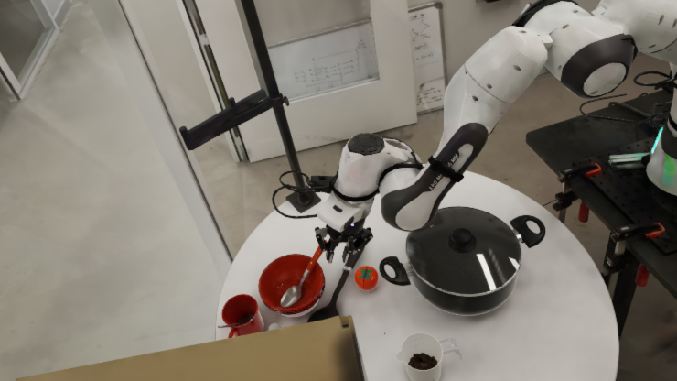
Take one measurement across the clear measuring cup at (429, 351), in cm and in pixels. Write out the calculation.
Physical span ~ 10.8 cm
Edge pixels: (407, 373), (445, 337)
Span in pixels = sqrt((445 - 407)**2 + (373 - 337)**2) = 52 px
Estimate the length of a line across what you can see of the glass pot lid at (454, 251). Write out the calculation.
Physical span ~ 24.4 cm
Edge pixels: (406, 251), (521, 251)
Span in pixels = 521 - 406 = 115 px
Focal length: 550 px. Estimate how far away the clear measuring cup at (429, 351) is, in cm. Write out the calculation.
Depth = focal length * physical span / span in pixels = 550 * 10.8 / 52 = 114.2 cm
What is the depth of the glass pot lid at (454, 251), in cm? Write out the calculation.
Depth = focal length * physical span / span in pixels = 550 * 24.4 / 115 = 116.7 cm
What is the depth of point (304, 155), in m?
2.901
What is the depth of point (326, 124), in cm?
283.7
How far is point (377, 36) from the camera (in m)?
2.559
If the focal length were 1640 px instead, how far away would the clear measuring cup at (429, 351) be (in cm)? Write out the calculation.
Depth = focal length * physical span / span in pixels = 1640 * 10.8 / 52 = 340.6 cm
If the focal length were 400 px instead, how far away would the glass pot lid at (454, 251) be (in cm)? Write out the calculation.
Depth = focal length * physical span / span in pixels = 400 * 24.4 / 115 = 84.9 cm
